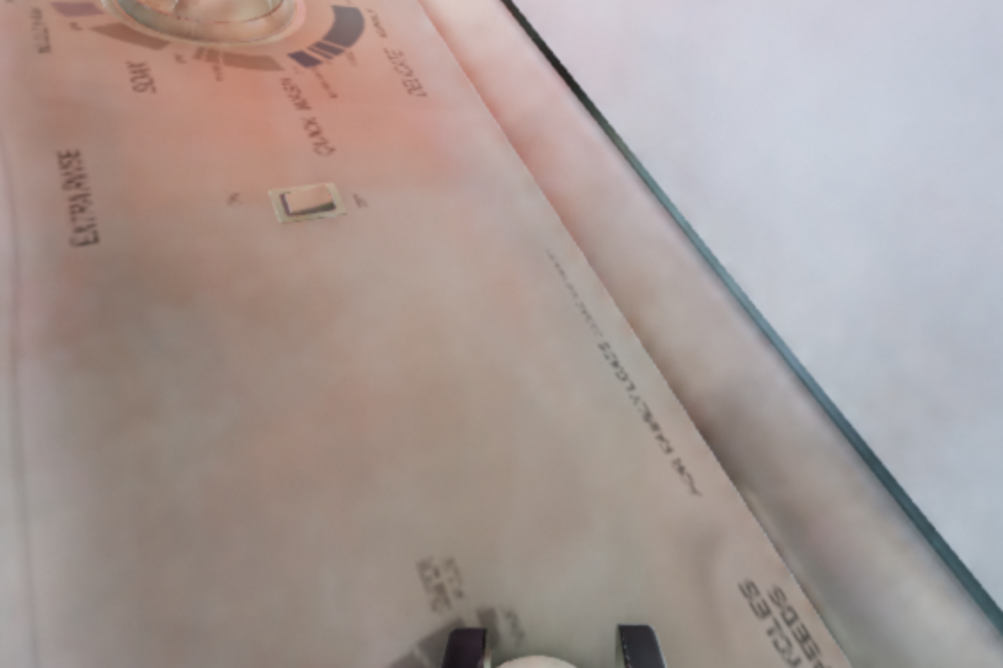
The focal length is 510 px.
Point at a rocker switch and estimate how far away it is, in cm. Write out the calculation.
Position in the image: (306, 203)
Edge pixels: (286, 202), (330, 196)
Size in the image = √((330 - 286)² + (202 - 196)²) = 44 px
Real size ≈ 1.4 cm
Depth = focal length · real size / size in the image = 510 · 1.4 / 44 = 16.2 cm
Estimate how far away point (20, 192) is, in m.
0.147
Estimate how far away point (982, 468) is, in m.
0.128
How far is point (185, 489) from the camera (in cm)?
11.7
